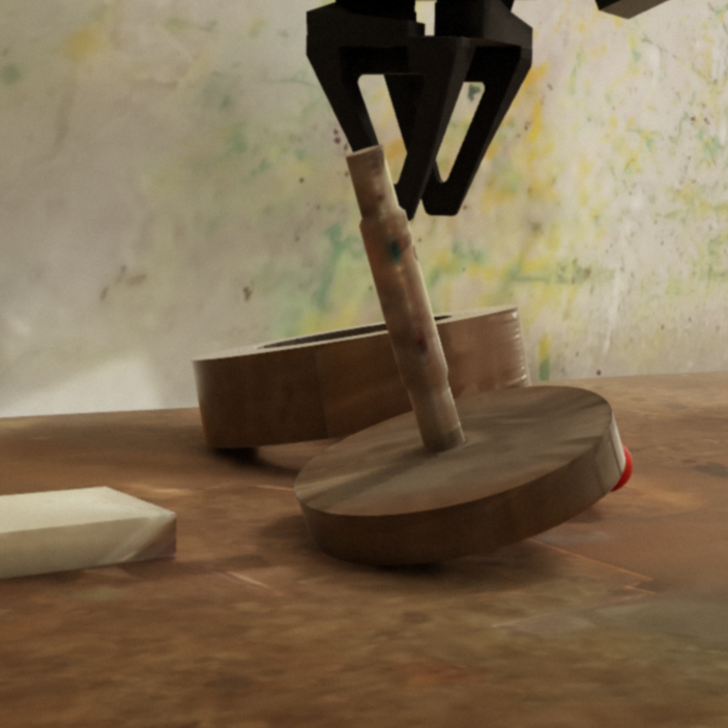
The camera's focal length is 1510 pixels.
Prompt: Estimate how far from the lens the surface at (x=486, y=456) is. Answer in a sentence.
Response: It's 0.461 metres away.

Prompt: What depth would a depth sensor at the camera report for the rotor at (x=543, y=459)? Tell me briefly.
Response: Roughly 0.447 metres from the viewpoint.

Prompt: Let me know the depth of the surface at (x=380, y=345). Answer in a sentence.
Response: That's 0.557 metres.

Prompt: Is distance camera to the surface at (x=444, y=93) smaller than 1 metre? (Y/N)
Response: Y.

Prompt: So how far away from us is the surface at (x=495, y=518) in this picture? Tell me briefly.
Response: Somewhere near 0.430 metres.

